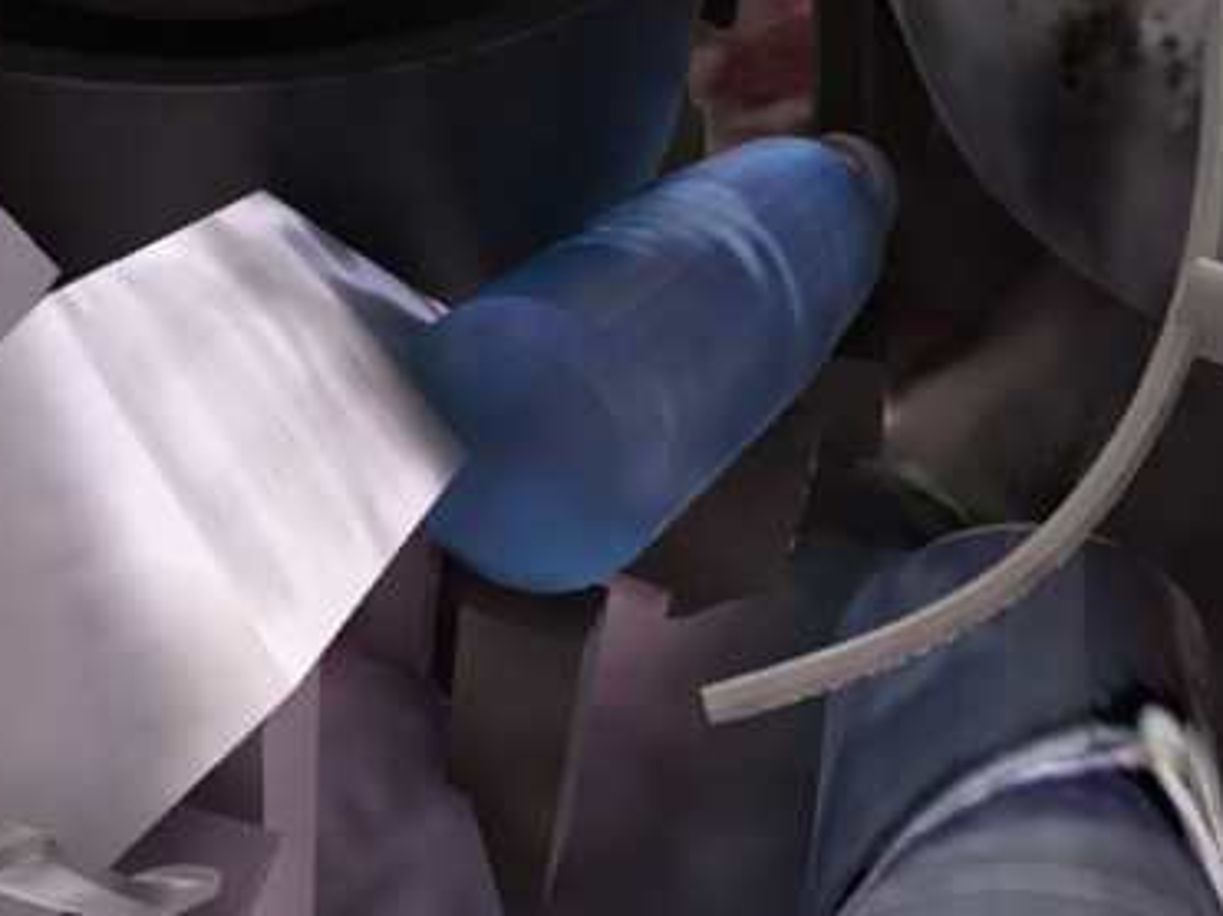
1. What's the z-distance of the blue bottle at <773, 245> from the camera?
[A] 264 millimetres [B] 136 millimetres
A
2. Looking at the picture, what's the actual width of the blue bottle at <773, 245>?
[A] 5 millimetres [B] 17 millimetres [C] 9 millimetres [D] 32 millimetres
D
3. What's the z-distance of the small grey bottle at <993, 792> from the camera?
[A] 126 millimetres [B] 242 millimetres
B
